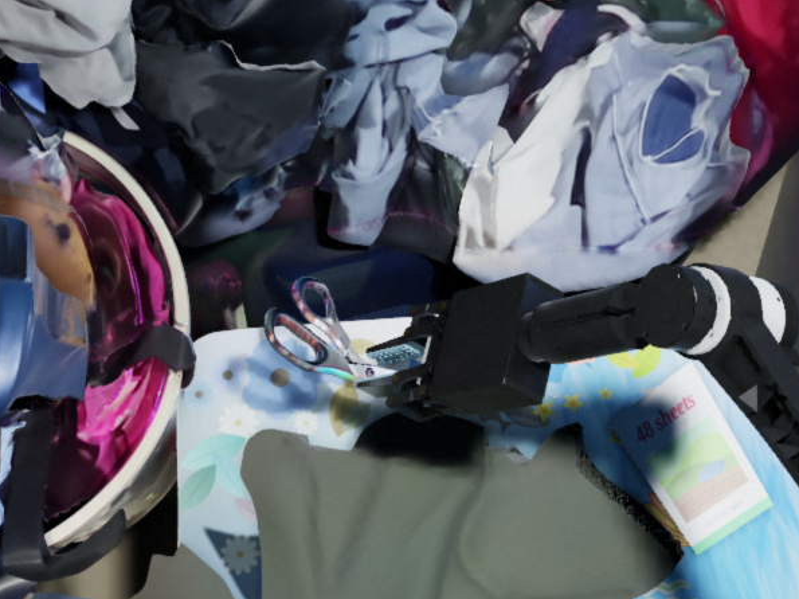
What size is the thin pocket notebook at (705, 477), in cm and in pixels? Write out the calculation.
Physical size ≈ 14.7 cm
Edge pixels: (649, 392), (738, 527)
Size in the image = sqrt((738 - 649)^2 + (527 - 392)^2) = 162 px
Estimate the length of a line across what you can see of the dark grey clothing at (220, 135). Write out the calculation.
Physical size ≈ 15.0 cm
Edge pixels: (212, 194), (232, 50)
Size in the image = sqrt((232 - 212)^2 + (194 - 50)^2) = 145 px
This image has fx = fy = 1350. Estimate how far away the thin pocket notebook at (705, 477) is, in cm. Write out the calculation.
Distance from the camera = focal length * physical size / size in the image = 1350 * 14.7 / 162 = 122.5 cm
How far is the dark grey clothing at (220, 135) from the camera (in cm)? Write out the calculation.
Distance from the camera = focal length * physical size / size in the image = 1350 * 15.0 / 145 = 139.7 cm
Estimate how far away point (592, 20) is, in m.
1.700
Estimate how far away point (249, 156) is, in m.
1.429
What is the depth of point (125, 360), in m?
1.310
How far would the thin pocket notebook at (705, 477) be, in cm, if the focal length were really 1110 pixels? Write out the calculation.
Distance from the camera = focal length * physical size / size in the image = 1110 * 14.7 / 162 = 100.7 cm
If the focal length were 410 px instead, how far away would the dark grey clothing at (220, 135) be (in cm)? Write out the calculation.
Distance from the camera = focal length * physical size / size in the image = 410 * 15.0 / 145 = 42.4 cm
